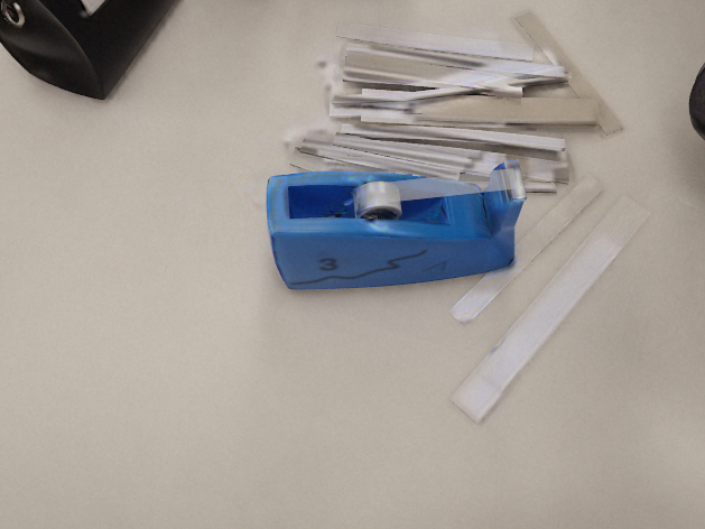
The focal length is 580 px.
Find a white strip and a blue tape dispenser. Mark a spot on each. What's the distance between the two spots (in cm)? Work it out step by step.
White strip: pixel (567, 291), depth: about 51.6 cm
Blue tape dispenser: pixel (359, 213), depth: about 46.3 cm
Offset in the image plane: about 20.0 cm
Depth offset = 51.6 - 46.3 = 5.3 cm
Straight-line distance = sqrt(offset in the image plane^2 + depth offset^2) = sqrt(20.0^2 + 5.3^2) = 20.7 cm
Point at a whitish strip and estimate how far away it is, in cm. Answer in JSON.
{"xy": [525, 249], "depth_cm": 53.3}
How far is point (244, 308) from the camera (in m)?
0.526
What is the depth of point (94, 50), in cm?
55.8
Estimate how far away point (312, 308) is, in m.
0.523
